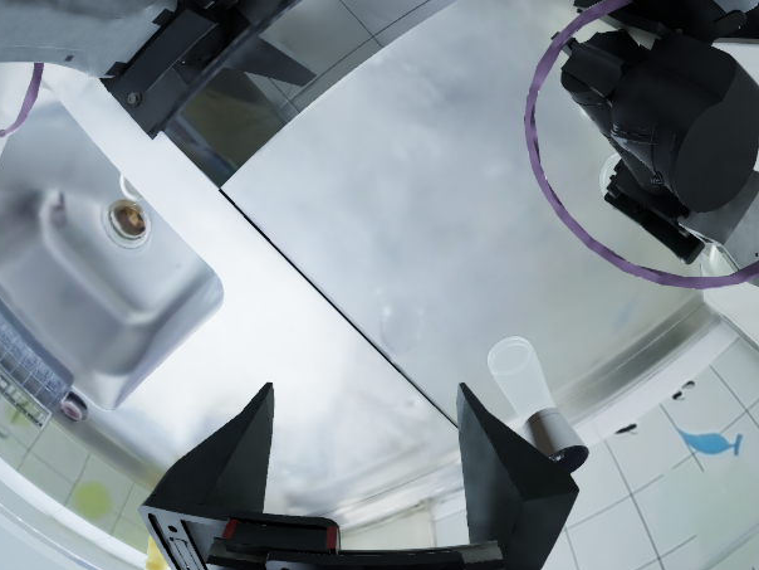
Prompt: Give me the range from the camera to point column 650, row 186. (in cm)
Response: 19.7 centimeters.

Prompt: how far is the hand from point column 551, row 419 at the finger tips
(in cm)
Response: The gap is 24.9 centimeters.

Prompt: How much must you move, and which ways, to put your fingers on point column 179, row 55? (in cm)
Response: Point column 179, row 55 is 11.9 centimeters left, 19.6 centimeters up and 6.6 centimeters forward.

Prompt: Up or down in my own frame, to aim at point column 650, row 186?
Response: Up in the wrist-cam view.

